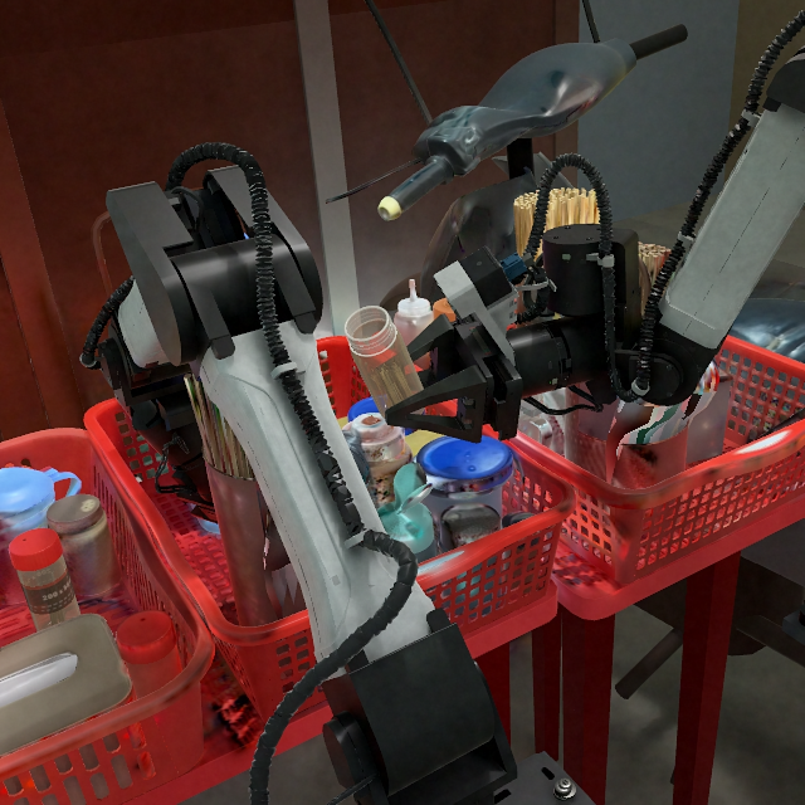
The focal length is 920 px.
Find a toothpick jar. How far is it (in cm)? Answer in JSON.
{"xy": [394, 370], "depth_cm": 67.9}
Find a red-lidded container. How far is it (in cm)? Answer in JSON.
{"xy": [28, 549], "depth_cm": 79.2}
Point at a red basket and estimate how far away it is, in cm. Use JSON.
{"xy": [723, 472], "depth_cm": 81.1}
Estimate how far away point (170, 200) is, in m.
0.56
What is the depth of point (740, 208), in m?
0.63
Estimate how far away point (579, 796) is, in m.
0.57
